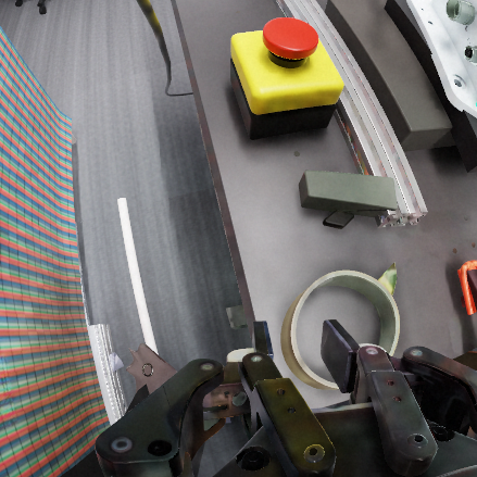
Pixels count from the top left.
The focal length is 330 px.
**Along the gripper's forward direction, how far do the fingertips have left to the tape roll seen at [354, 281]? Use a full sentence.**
The remaining forward travel before the fingers are even with the tape roll seen at [354, 281] is 64 mm.

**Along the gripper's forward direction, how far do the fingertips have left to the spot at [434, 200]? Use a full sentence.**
The remaining forward travel before the fingers are even with the spot at [434, 200] is 104 mm.

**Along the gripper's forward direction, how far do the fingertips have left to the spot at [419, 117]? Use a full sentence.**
The remaining forward travel before the fingers are even with the spot at [419, 117] is 87 mm.

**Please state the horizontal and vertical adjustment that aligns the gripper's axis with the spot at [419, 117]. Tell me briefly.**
The gripper should go 125 mm right and 143 mm up.

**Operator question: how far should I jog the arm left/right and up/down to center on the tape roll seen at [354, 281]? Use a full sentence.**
Getting the TCP in line with the tape roll seen at [354, 281] takes 57 mm right and 12 mm up.

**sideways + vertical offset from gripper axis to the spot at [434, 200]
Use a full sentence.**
To center the spot at [434, 200] on the tool axis, the gripper moves 151 mm right and 74 mm up.

